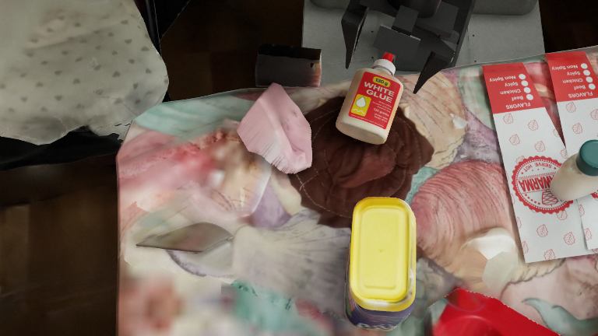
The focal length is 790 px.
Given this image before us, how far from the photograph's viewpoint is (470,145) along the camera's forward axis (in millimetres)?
967

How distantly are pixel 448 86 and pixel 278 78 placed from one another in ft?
0.741

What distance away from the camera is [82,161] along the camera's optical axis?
1.776 m

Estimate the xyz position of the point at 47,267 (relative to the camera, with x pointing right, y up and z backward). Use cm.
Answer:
(-52.4, -20.9, -165.9)

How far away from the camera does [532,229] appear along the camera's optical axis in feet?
2.977

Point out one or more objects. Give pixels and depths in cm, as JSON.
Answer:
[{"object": "white glue bottle", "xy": [374, 91], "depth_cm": 95.4}, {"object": "paper bag", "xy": [542, 239], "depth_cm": 90.2}]

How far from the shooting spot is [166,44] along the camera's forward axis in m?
1.926

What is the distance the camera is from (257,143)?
3.055 ft

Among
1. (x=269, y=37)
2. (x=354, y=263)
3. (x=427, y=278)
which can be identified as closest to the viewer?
(x=354, y=263)

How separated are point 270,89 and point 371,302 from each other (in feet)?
0.970

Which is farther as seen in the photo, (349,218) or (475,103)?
(475,103)

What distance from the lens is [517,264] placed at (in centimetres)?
89.7

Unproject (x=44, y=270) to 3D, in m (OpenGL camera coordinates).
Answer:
(-0.530, -0.213, -1.656)

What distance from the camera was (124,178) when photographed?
0.940 meters

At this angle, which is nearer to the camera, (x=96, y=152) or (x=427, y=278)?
(x=427, y=278)

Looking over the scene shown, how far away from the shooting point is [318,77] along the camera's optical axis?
92.4 centimetres

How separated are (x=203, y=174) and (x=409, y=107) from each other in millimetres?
269

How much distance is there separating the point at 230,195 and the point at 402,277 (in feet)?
0.794
